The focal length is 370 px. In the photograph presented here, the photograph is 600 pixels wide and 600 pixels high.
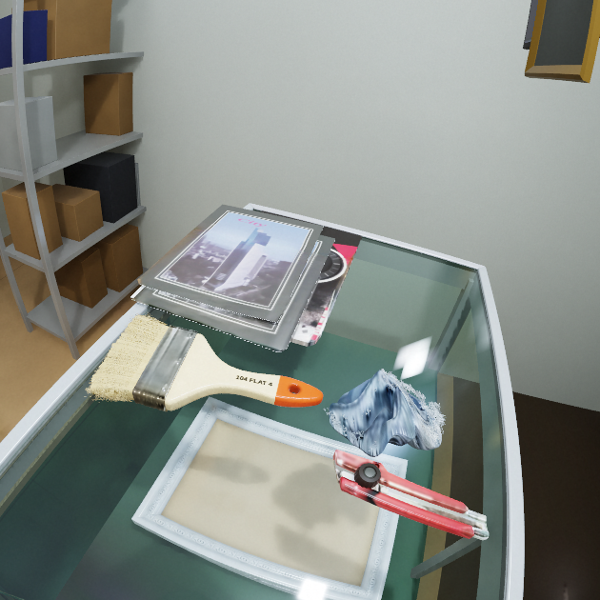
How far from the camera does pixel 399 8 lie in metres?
1.025

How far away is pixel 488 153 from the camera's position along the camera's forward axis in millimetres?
1241

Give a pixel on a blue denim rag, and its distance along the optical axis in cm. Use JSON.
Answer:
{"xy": [374, 407], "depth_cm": 33.5}

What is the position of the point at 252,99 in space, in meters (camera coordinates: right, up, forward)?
(-0.197, 0.842, 1.394)

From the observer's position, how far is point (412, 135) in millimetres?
1300

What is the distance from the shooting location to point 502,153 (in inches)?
48.07

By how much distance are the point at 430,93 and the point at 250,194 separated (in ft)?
3.003

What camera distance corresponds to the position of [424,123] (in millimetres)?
1258

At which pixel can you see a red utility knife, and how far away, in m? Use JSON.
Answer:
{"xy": [359, 478], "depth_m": 0.287}

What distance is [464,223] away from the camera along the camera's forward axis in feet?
4.699

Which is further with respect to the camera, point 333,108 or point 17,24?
point 333,108

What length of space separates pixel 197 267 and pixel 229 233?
0.115 metres

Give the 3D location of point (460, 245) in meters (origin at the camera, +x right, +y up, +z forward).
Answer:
(0.696, 0.230, 1.491)

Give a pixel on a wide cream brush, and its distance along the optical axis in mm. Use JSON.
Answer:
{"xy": [161, 372], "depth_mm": 346}

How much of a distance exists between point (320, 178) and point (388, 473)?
4.559 feet

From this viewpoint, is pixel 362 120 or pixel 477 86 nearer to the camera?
pixel 477 86

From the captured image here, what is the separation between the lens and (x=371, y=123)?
1.321m

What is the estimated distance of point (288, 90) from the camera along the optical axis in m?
1.335

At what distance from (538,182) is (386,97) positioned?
0.704 metres

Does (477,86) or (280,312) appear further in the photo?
(477,86)
